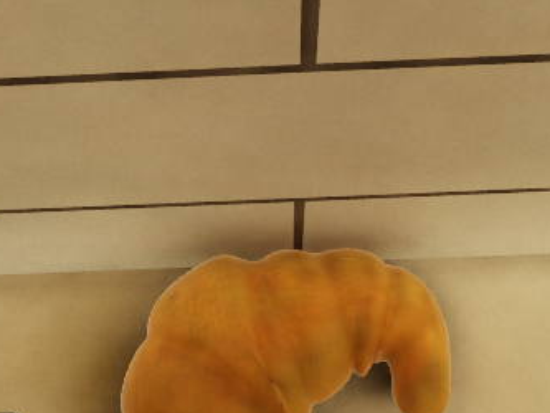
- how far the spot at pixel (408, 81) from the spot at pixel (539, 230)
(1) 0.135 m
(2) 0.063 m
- (2)
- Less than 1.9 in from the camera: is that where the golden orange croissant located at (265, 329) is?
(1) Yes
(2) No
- (2)
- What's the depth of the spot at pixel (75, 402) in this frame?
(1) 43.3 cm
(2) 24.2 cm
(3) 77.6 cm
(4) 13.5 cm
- (4)
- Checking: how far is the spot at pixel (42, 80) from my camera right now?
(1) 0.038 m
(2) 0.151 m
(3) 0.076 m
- (3)
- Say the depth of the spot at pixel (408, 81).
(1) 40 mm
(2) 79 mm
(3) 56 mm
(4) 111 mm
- (2)
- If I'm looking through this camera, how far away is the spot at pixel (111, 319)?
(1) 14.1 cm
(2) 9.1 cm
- (1)
